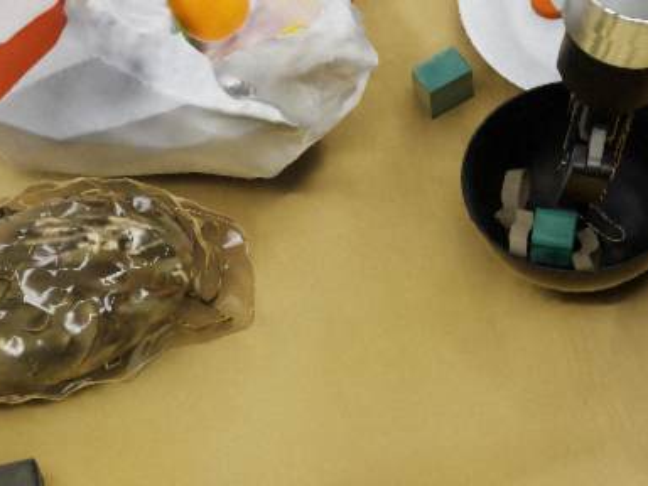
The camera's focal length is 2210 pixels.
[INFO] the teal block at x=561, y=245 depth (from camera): 5.3 ft
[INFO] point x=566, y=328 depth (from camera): 5.3 ft
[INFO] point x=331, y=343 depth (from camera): 5.3 ft
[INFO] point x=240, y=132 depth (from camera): 5.2 ft
